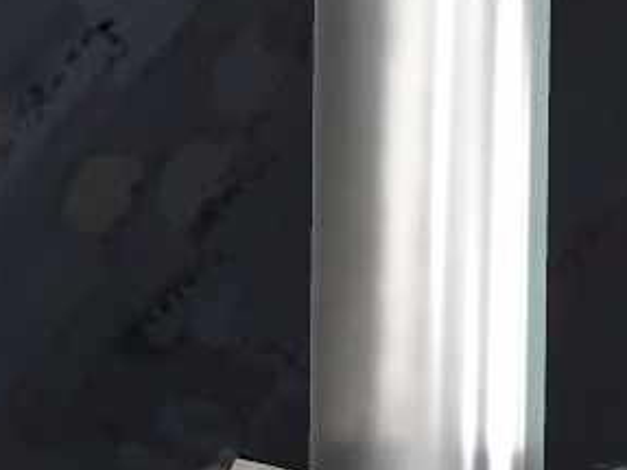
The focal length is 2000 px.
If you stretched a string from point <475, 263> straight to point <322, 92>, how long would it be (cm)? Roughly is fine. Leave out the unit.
1
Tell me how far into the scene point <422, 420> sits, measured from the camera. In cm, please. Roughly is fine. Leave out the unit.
8
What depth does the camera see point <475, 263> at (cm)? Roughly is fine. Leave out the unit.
8
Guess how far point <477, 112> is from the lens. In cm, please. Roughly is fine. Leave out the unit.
8
